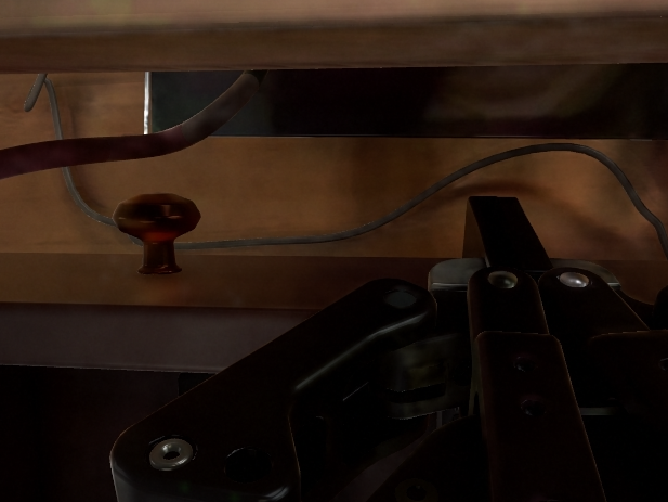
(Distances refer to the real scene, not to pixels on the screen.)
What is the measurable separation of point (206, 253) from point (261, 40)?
2.479ft

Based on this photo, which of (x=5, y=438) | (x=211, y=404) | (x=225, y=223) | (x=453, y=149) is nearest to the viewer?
(x=211, y=404)

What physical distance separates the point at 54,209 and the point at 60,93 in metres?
0.134

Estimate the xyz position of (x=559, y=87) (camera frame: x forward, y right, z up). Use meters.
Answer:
(0.636, 0.198, 0.144)

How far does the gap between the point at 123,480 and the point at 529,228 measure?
9.6 centimetres

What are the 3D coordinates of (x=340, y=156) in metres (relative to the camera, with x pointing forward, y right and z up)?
(0.787, 0.007, 0.103)

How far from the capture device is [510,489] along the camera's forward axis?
76 mm

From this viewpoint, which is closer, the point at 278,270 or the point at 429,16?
the point at 429,16

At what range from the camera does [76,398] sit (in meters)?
0.278

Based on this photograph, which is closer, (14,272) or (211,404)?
(211,404)

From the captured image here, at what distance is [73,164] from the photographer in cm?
19.8

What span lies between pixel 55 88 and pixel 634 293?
787 millimetres

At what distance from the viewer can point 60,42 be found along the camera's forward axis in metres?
0.085

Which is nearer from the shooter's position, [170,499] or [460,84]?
[170,499]

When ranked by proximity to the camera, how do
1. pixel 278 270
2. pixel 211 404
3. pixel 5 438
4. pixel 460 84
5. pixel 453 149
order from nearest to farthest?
1. pixel 211 404
2. pixel 278 270
3. pixel 5 438
4. pixel 460 84
5. pixel 453 149

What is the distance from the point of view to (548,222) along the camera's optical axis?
2.487 ft

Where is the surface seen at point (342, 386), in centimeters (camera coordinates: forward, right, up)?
(10.6, 0.1, -2.0)

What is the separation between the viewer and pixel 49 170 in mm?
846

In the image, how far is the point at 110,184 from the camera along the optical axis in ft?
2.740

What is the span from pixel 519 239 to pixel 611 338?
0.045 meters

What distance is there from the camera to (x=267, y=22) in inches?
2.90

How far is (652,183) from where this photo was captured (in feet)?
2.416

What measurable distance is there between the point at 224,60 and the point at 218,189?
72.5 cm
